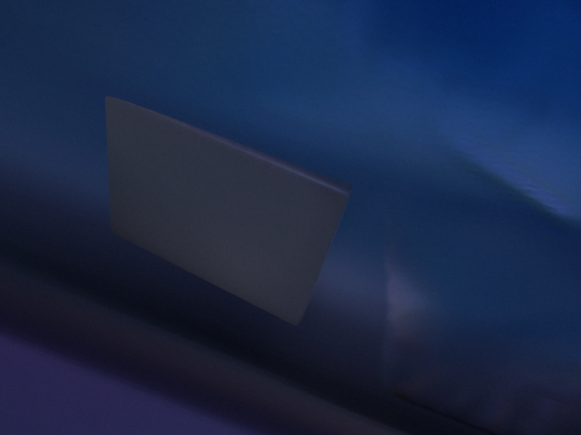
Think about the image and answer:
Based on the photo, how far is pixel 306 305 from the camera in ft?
0.638

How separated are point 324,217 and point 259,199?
0.073ft

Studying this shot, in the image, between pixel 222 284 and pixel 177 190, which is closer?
pixel 177 190

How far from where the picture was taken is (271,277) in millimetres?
191

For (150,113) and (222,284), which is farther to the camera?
(222,284)

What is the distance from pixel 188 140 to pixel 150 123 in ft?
0.044

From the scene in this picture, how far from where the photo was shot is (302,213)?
0.168m

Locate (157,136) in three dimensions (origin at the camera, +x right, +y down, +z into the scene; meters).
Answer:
(-0.042, -0.026, 0.172)

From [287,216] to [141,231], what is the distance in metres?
0.064

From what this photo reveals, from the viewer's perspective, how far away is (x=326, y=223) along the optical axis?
0.167 meters

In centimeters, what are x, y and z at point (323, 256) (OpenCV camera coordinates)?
(1.1, 1.3, 17.6)

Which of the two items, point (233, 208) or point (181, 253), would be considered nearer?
point (233, 208)

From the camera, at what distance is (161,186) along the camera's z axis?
185 millimetres

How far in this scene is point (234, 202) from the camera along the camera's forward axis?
177 mm

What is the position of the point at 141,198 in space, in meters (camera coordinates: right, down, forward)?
(-0.053, -0.007, 0.193)

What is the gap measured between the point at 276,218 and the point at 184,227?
0.126 ft

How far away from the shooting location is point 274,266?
7.37 inches

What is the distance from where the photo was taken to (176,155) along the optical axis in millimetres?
174

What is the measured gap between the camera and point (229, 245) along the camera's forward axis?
0.623 feet

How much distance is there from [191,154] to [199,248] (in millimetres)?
40
